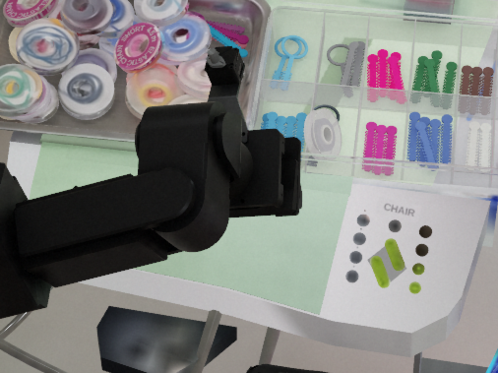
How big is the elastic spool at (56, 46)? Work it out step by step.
Actual size: about 6.2 cm
Edge pixels: (15, 46), (79, 46)
Size in pixels = 79 - 15 = 64 px
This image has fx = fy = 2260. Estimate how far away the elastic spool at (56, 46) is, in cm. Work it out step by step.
Depth = focal length * actual size / size in pixels = 2260 * 6.2 / 64 = 218.9 cm
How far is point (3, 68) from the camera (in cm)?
218.8
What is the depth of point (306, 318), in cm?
213.3
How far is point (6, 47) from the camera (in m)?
2.25
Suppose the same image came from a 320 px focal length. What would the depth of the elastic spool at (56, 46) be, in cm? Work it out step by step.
Depth = focal length * actual size / size in pixels = 320 * 6.2 / 64 = 31.0 cm
